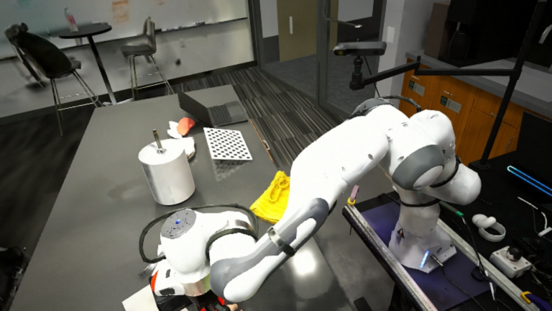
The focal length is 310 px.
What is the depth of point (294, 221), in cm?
52.0
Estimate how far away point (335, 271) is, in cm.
199.2
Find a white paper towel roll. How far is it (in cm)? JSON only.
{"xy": [180, 184], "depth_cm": 121.4}
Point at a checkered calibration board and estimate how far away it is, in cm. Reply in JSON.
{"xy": [224, 142], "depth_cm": 155.7}
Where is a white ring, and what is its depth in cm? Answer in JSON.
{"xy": [479, 221], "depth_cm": 114.7}
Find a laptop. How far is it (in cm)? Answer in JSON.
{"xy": [237, 113], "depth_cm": 188.8}
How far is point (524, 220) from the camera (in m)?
1.18
